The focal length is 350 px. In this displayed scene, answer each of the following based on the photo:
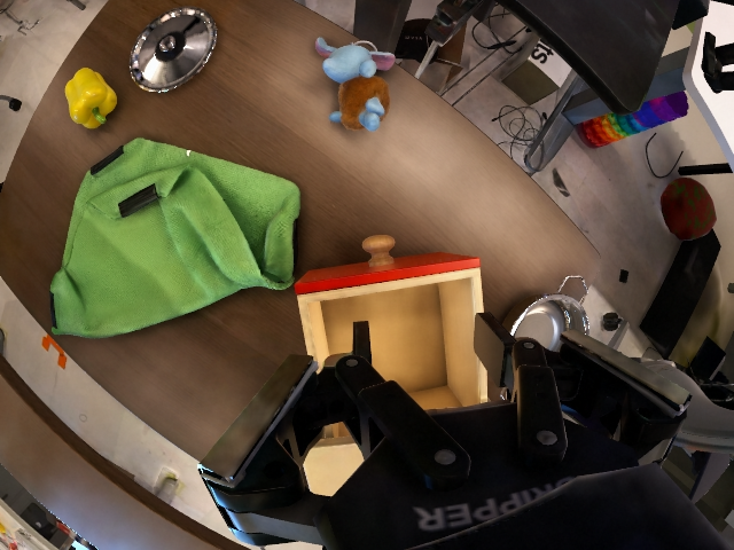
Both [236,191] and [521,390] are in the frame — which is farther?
[236,191]

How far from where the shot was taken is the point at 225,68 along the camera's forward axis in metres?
0.26

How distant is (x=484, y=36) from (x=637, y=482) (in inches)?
48.92

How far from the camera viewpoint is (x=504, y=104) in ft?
3.10

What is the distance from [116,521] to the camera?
0.607ft

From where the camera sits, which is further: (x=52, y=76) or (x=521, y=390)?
(x=52, y=76)

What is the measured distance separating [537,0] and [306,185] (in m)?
0.26

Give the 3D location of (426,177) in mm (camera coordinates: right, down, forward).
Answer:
(51, -84, 286)

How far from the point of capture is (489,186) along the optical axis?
291mm

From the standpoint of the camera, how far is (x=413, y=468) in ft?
0.23

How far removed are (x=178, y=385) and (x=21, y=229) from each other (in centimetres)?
27.5

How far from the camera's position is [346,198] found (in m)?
0.28

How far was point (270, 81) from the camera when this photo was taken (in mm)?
262

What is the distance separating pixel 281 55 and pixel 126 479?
378 millimetres

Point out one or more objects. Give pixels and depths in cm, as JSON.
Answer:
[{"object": "silver pot lid", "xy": [173, 39], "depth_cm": 23.4}, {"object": "toy", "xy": [358, 71], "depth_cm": 24.1}, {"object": "green cloth", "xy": [159, 218], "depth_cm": 26.8}, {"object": "yellow bell pepper", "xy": [95, 96], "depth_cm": 21.3}]

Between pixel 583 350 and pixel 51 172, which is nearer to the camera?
pixel 583 350

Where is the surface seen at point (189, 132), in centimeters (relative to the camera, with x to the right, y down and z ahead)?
(-15.9, -12.8, 26.3)

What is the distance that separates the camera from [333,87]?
0.27 metres
